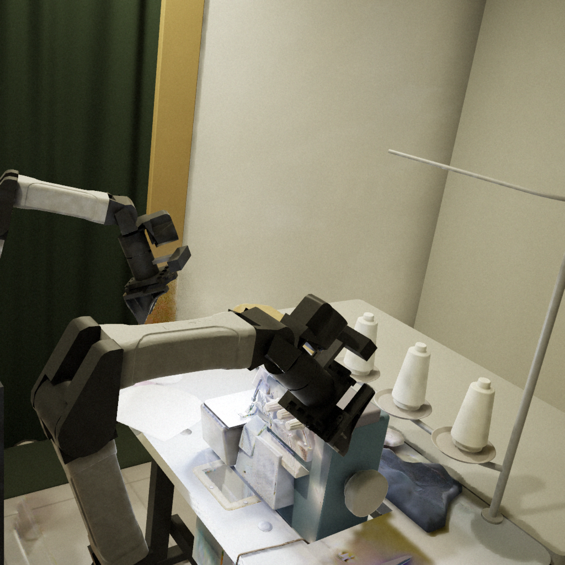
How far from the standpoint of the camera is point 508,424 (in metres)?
1.58

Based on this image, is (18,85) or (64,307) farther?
(64,307)

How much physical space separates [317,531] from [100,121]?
159.3 cm

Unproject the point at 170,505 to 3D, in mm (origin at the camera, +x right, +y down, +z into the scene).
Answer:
(-324, 643, 1910)

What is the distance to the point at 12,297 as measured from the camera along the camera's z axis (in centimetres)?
222.7

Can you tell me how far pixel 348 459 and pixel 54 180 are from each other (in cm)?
152.7

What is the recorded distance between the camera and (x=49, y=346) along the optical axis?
2.38m

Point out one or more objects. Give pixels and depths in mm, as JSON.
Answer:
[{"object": "white fabric", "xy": [167, 411], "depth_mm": 1413}, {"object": "dark blue-grey cloth", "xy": [425, 495], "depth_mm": 1231}]

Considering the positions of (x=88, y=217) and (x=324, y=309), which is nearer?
(x=324, y=309)

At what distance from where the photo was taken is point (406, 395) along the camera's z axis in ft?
4.31

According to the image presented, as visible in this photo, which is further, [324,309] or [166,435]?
[166,435]

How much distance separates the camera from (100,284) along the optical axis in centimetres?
242.2

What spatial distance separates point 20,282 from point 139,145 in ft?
2.04

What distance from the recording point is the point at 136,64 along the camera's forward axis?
219.3cm

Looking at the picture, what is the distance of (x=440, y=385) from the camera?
171.9cm

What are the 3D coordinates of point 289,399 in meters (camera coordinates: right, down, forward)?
(0.011, 0.172, 0.975)

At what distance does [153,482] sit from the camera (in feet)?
6.12

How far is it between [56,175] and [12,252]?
290 mm
